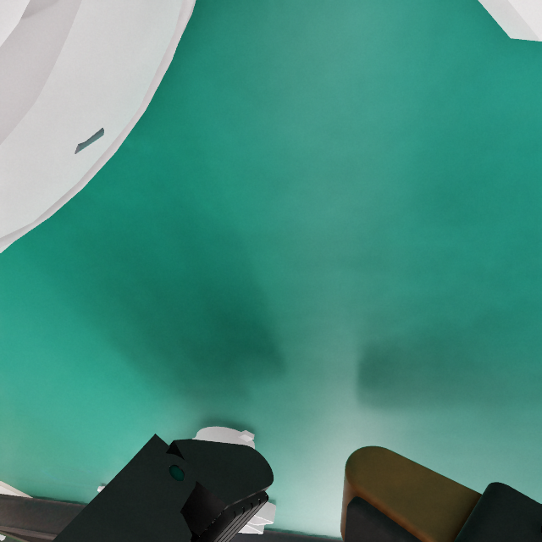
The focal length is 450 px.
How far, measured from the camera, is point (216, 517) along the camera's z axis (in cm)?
9.7

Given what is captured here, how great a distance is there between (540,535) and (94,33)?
0.355ft

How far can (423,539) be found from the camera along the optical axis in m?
0.092

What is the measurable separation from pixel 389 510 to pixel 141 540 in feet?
0.174

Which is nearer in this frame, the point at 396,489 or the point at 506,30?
the point at 506,30

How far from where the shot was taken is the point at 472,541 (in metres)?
0.085

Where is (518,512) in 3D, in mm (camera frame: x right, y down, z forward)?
(50, 49, 90)

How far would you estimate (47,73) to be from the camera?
49 mm

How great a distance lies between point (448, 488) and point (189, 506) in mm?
58

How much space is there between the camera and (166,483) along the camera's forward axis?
8.9 cm

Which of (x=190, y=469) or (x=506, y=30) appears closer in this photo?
(x=506, y=30)

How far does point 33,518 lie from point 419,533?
316 millimetres

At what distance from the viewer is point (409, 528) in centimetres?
9.4

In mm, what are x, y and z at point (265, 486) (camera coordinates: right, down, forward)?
(-1, 54, 111)

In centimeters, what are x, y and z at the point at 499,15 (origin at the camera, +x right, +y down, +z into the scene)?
(1.1, -1.2, 2.1)

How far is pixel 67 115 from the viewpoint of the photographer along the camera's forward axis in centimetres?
1.8

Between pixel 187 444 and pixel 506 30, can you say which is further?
pixel 187 444

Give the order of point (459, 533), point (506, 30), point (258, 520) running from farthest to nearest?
point (258, 520) > point (459, 533) > point (506, 30)

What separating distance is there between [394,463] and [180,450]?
0.167ft

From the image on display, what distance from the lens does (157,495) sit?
8.4 centimetres

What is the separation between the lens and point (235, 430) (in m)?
0.156

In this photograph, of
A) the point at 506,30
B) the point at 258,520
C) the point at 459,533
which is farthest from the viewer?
the point at 258,520

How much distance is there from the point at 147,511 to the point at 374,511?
1.94 inches
